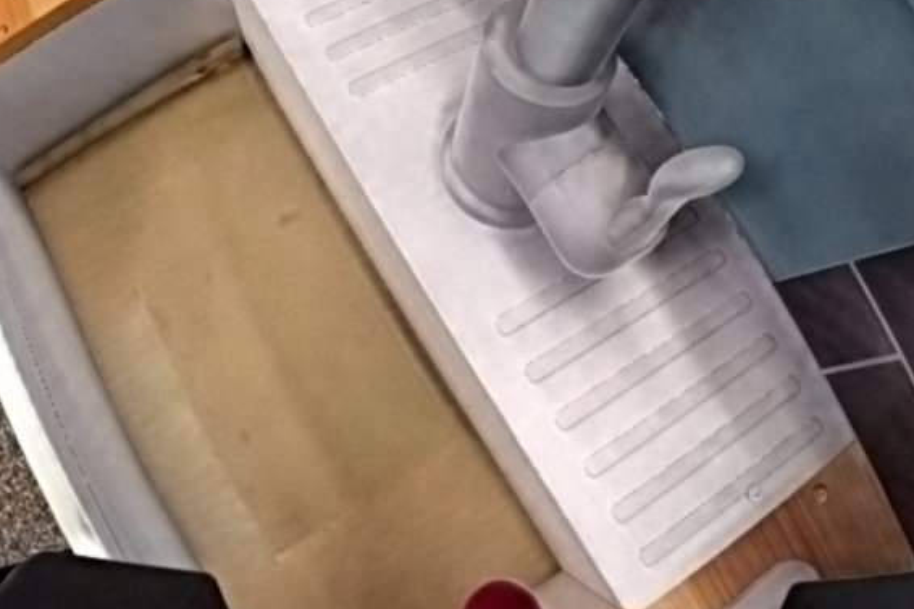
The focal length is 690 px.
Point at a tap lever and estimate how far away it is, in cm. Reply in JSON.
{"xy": [590, 215], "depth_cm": 17.7}
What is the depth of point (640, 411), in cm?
23.2
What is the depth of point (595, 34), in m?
0.140
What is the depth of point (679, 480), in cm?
23.1
